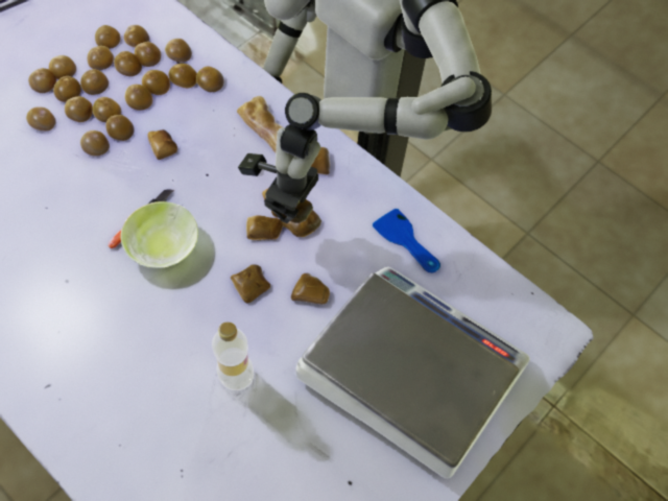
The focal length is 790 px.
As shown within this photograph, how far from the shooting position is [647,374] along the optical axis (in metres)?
2.606

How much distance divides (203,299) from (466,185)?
1.550 m

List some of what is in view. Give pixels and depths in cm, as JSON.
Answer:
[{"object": "light green bowl", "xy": [176, 229], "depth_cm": 170.1}, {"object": "long brown dough log", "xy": [264, 124], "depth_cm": 182.1}, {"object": "white digital scale", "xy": [386, 383], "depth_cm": 144.5}, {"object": "dough ball", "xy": [146, 50], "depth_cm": 191.5}]

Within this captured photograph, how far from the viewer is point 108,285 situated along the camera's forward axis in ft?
5.388

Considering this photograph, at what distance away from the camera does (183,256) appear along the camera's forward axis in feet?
5.426

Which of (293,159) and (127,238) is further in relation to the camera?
(127,238)

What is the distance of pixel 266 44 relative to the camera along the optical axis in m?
3.234

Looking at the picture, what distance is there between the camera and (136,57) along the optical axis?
1.914 metres

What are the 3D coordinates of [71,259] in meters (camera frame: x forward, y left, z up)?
(1.668, 0.556, -0.019)

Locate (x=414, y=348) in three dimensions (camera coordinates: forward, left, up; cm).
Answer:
(148.5, -15.3, -18.4)

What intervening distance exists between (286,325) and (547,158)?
68.95 inches

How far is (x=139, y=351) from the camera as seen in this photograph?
1.575 metres

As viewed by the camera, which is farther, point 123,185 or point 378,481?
point 123,185

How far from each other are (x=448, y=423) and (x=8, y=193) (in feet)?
3.518

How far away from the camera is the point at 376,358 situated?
57.84 inches

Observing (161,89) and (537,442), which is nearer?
(161,89)

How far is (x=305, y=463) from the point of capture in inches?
58.35

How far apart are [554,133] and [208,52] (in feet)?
5.325
